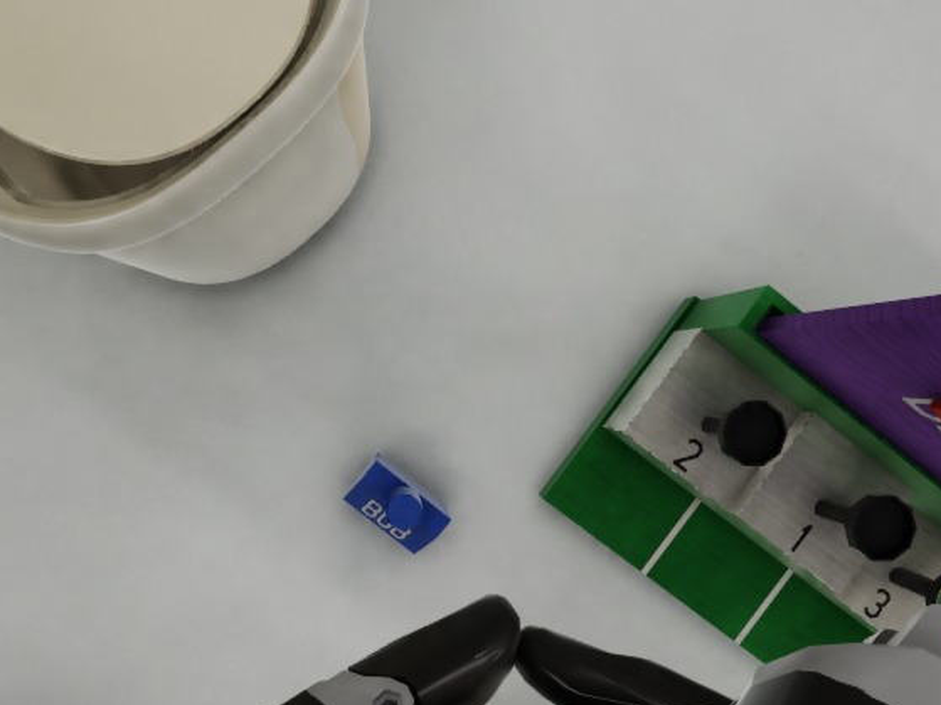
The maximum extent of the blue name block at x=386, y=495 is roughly 41 millimeters.
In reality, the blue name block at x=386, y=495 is 25 millimeters wide.
